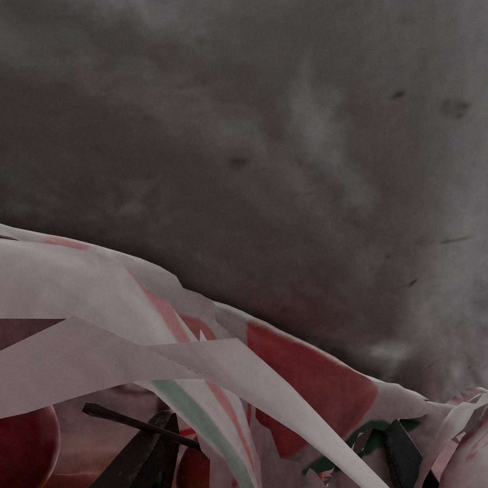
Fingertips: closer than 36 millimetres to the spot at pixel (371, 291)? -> No.
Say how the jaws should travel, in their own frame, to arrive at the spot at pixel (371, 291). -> 27 millimetres to the right; 36 millimetres up; 14 millimetres forward.
